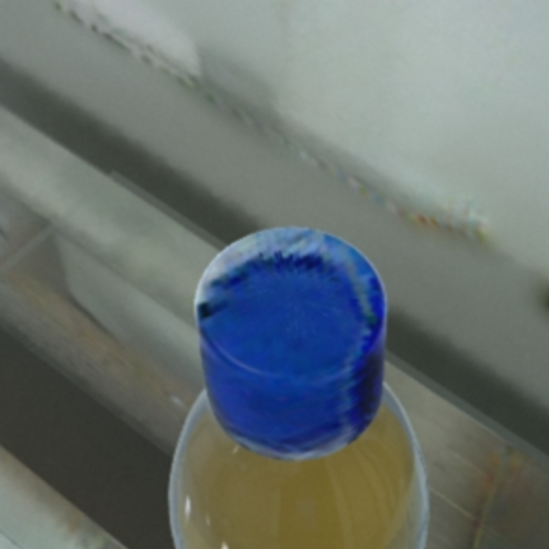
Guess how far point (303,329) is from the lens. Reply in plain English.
Point (303,329) has a depth from the camera of 183 millimeters.
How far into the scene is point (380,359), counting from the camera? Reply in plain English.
As far as I can tell, point (380,359) is 190 millimeters from the camera.
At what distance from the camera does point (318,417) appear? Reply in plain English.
The z-distance from the camera to point (318,417) is 187 millimeters.
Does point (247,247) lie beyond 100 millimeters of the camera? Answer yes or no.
yes
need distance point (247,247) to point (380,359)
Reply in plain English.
The estimated distance from point (380,359) to point (247,247) is 28 millimeters.
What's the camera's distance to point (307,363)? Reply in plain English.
The estimated depth of point (307,363) from the camera is 179 millimeters.
